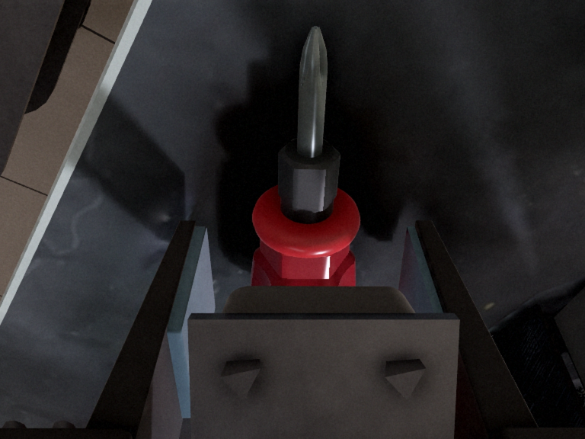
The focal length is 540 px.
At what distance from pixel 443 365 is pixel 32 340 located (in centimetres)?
18.1

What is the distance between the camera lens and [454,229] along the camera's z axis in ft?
0.518

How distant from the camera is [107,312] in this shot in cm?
18.5

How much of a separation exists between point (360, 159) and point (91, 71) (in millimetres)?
904

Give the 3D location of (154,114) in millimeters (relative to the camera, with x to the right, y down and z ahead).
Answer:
(-33, -25, 131)

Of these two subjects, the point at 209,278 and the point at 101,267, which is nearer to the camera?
the point at 209,278

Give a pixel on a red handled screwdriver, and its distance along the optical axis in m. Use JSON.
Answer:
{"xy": [319, 230], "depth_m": 0.127}

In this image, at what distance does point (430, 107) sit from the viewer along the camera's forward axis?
130 millimetres

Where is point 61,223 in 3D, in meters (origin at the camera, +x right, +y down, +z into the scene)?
(-0.066, 0.001, 0.156)

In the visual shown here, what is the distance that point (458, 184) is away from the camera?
0.481ft

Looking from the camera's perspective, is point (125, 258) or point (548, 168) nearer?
point (548, 168)

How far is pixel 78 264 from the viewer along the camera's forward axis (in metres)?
0.168

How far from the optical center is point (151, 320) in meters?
0.111

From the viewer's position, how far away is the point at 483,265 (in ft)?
0.555

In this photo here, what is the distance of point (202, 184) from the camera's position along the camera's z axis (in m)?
0.147

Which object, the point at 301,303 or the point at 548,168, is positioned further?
the point at 548,168

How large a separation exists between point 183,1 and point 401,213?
0.263 feet
